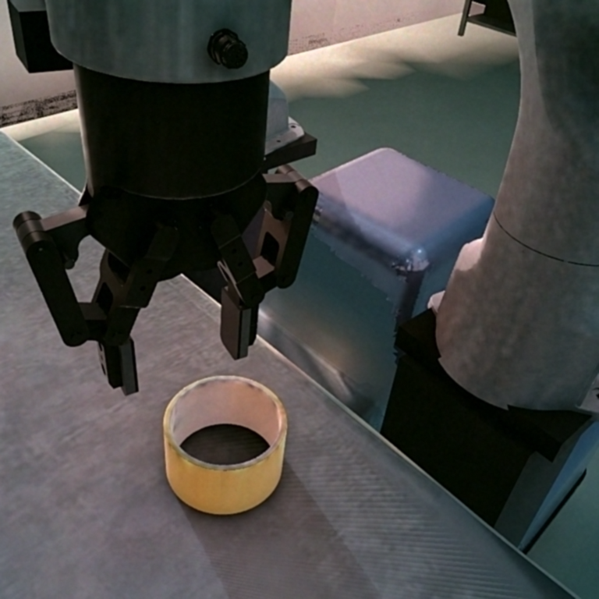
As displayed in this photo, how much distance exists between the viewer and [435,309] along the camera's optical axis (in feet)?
2.010

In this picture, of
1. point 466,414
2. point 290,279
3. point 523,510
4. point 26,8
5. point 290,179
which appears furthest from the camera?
point 523,510

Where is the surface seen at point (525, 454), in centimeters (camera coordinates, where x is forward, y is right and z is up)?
(52.2, 18.2, -12.5)

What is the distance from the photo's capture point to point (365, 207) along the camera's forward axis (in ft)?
2.425

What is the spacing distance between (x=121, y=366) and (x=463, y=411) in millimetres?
337

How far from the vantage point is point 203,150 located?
238mm

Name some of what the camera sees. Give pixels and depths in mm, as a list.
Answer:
- yellow tape roll [256,476]: 435 mm

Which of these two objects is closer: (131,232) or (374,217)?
(131,232)

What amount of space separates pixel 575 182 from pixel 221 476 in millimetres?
301

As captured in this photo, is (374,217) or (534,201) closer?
(534,201)

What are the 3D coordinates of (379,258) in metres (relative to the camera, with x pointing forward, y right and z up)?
(0.701, 0.087, 0.044)

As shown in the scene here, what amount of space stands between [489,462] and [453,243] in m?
0.259

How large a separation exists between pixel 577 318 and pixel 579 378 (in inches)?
2.25

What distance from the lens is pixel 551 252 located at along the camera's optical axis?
0.458 meters

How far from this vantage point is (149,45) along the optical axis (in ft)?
0.672

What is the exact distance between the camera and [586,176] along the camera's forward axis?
1.374ft

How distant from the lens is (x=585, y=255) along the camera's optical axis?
1.479ft

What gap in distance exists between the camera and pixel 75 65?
0.234m
